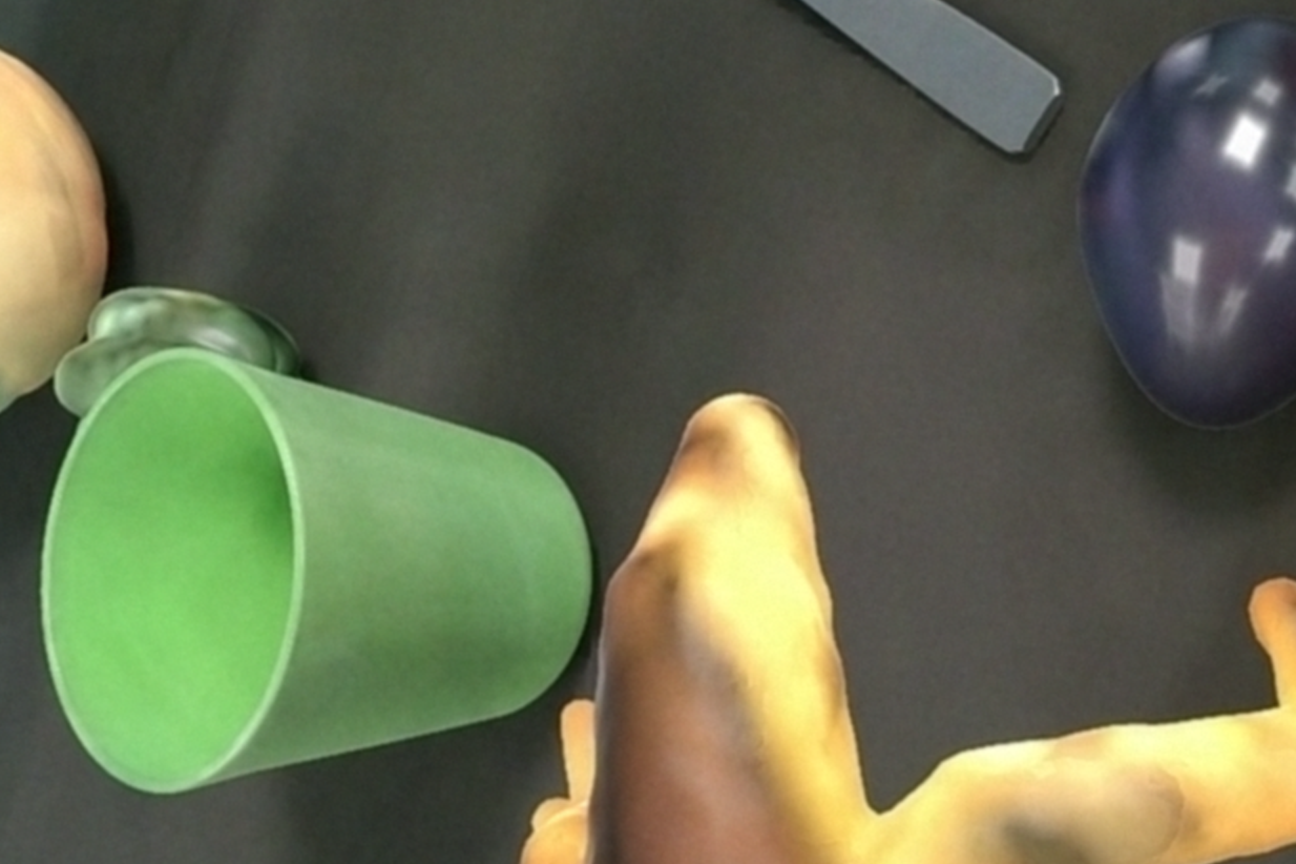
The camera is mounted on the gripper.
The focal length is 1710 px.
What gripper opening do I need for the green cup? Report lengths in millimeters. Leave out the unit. 68
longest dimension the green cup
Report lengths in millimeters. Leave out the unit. 98
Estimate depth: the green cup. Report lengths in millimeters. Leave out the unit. 341
